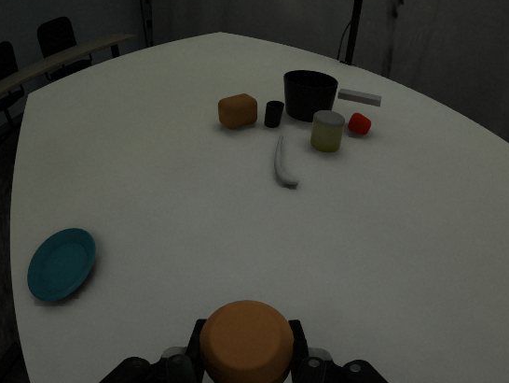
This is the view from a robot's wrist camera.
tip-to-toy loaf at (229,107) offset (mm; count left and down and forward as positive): 39, -187, 283
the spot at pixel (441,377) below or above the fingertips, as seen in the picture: below
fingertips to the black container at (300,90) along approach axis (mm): 300
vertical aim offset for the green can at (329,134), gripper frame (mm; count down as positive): -141
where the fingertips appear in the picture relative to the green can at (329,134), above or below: below
